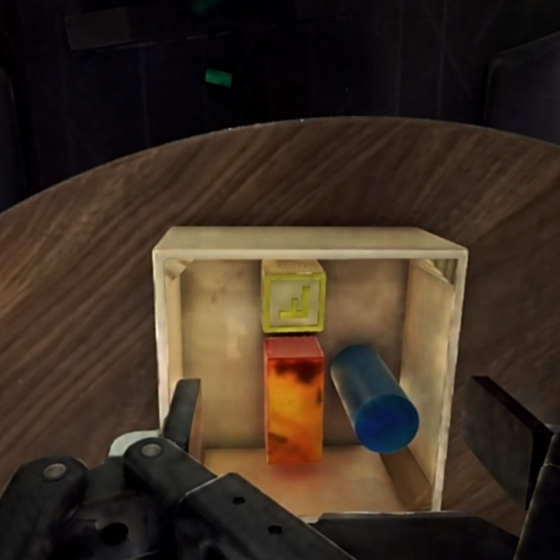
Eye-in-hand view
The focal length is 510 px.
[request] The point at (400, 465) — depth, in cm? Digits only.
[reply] 27.0
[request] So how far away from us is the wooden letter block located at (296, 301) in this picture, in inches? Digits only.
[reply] 9.4
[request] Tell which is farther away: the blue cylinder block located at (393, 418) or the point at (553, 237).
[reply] point at (553, 237)
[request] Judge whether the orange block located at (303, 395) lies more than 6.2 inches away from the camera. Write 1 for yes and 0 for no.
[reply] 1
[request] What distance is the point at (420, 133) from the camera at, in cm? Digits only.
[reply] 26.1
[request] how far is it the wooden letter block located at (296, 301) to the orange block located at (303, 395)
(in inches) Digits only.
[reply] 2.0
